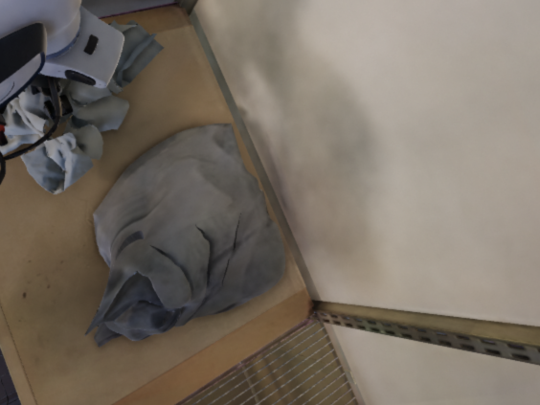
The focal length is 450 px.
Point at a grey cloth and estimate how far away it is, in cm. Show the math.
Location: (177, 202)
Edge pixels: (139, 158), (194, 318)
Size in the image = √((194 − 139)² + (318 − 158)²) = 169 px
True size ≈ 25.1 cm
Distance = focal length × true size / size in the image = 450 × 25.1 / 169 = 66.8 cm
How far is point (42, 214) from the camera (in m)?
0.647
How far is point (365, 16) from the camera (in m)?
0.508
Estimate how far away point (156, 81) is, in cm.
77.0
